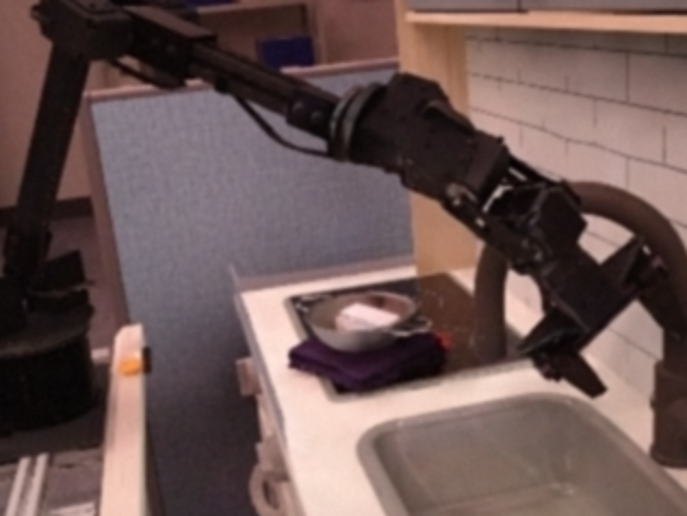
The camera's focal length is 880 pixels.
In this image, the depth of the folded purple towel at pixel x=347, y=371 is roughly 73 centimeters.
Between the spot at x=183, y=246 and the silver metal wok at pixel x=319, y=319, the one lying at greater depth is the spot at x=183, y=246.
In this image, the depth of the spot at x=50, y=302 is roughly 73 centimeters.
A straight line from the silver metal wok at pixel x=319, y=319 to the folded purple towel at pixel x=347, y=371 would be 8 centimeters long.
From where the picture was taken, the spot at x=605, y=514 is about 64 centimeters away.
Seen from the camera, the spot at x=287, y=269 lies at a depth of 111 centimeters.
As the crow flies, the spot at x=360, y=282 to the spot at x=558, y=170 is 31 centimeters.
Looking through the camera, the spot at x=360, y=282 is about 101 centimeters away.
